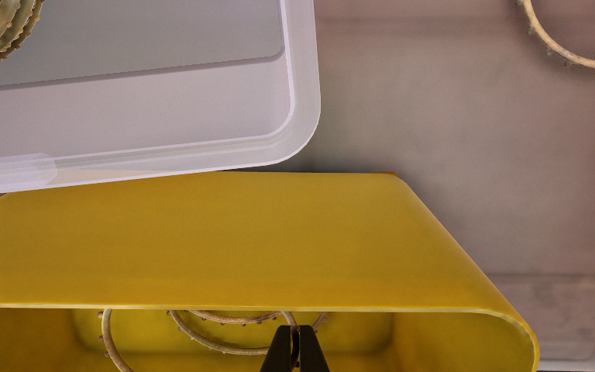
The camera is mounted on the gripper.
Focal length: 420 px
depth to the thin gold bangle at [108, 337] (centimetres): 11.7
the point at [54, 236] → the thin gold bangle at [108, 337] length (centimetres): 4.5
larger camera distance the point at [538, 163] or the point at [577, 63]: point at [538, 163]
the point at [54, 236] depth estimate (centimetres): 8.5
camera-to-point at [329, 304] distance (centimetres): 6.6
depth of the point at [531, 245] (centimetres): 14.4
d(the point at [531, 245], the point at [427, 60]) (centimetres): 7.5
the point at [542, 67] depth from viewpoint (centimetres): 11.9
